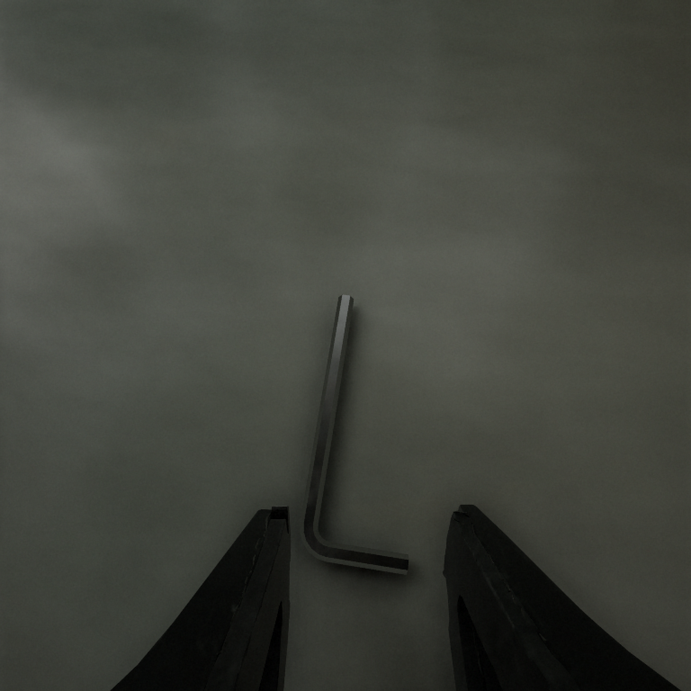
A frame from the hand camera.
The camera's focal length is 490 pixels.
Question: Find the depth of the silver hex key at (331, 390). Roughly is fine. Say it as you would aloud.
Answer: Twelve centimetres

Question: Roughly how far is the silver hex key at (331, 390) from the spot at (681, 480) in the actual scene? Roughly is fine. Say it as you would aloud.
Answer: Eight centimetres

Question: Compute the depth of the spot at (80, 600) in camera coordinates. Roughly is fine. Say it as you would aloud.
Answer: Ten centimetres

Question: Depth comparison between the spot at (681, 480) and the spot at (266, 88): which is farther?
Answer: The spot at (266, 88)

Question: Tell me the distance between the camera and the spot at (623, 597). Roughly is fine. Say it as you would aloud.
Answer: Ten centimetres

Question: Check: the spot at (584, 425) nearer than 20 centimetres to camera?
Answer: Yes

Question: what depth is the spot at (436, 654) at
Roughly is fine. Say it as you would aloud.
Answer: Ten centimetres

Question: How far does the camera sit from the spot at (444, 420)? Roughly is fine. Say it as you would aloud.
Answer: Twelve centimetres

